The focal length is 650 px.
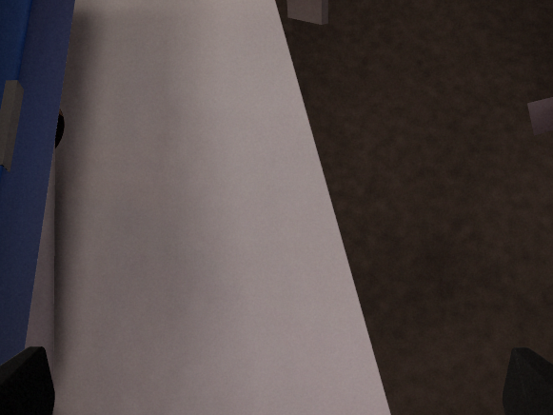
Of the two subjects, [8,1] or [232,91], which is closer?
[8,1]

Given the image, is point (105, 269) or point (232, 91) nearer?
point (105, 269)

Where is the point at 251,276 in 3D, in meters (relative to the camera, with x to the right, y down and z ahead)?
(-0.015, 0.042, 0.401)

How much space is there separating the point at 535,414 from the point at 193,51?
1.294 feet

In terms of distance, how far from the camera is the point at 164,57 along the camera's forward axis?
46.2 centimetres

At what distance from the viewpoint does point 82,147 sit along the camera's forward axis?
0.436 meters

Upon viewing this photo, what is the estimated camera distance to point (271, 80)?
453 millimetres

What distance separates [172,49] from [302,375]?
245 mm

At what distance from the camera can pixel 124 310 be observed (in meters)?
0.394

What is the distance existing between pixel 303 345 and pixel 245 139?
0.465ft

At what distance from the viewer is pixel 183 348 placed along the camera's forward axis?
1.264 ft

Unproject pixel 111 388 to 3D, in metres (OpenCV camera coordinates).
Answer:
(-0.095, 0.104, 0.378)

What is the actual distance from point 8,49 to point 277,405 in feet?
0.779

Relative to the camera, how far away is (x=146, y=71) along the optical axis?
0.457 meters

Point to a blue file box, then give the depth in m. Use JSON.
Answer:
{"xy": [4, 286], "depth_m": 0.291}

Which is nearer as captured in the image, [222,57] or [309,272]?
[309,272]

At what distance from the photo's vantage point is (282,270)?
1.319 feet

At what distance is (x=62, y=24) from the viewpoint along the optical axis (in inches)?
14.49
